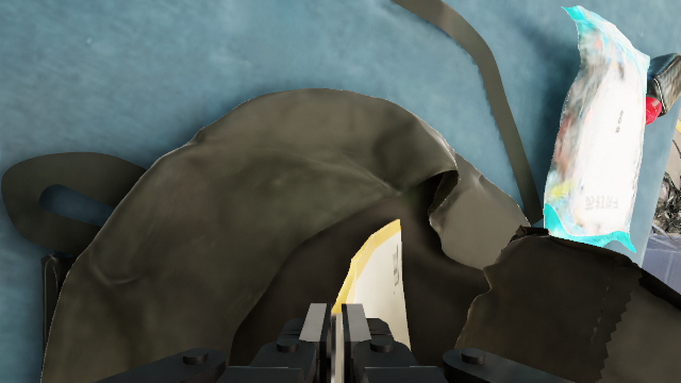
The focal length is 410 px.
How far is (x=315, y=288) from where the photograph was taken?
29.7cm

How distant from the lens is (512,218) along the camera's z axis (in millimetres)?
353

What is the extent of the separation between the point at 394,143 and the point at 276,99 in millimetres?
89

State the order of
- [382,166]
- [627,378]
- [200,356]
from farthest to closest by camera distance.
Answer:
[382,166] → [627,378] → [200,356]

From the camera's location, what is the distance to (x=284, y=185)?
10.85 inches

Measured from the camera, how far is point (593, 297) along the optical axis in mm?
161

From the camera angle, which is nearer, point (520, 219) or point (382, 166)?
point (382, 166)

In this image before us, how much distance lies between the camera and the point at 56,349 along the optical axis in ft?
0.678

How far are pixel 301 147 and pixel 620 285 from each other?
0.188 m

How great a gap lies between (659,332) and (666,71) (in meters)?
0.426

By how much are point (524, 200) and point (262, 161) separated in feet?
0.866

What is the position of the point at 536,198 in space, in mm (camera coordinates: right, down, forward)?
(192, 7, 406)

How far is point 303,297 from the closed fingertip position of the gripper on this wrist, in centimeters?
17.1

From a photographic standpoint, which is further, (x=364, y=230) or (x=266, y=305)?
(x=364, y=230)

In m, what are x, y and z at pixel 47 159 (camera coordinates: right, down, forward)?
(-0.160, -0.018, 0.226)

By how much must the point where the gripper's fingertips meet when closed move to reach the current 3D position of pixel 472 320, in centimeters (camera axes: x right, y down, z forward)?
(6.6, 1.7, 7.5)

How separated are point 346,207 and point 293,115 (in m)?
0.074

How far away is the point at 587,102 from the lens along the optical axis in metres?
0.368

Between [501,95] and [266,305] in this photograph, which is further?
[501,95]

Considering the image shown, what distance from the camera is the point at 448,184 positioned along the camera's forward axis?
0.307 metres

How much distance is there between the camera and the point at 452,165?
0.954 feet

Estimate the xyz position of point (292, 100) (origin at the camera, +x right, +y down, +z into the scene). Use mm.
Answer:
(-32, -60, 273)

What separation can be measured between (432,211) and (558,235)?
0.125 meters

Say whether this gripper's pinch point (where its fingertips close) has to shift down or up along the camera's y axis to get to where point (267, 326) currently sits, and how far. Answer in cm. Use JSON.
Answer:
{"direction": "down", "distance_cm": 4.6}

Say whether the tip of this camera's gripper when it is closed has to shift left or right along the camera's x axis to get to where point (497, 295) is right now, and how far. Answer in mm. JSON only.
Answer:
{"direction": "right", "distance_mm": 78}

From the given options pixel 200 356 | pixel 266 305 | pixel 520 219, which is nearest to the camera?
pixel 200 356

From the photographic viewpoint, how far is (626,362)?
0.147 metres
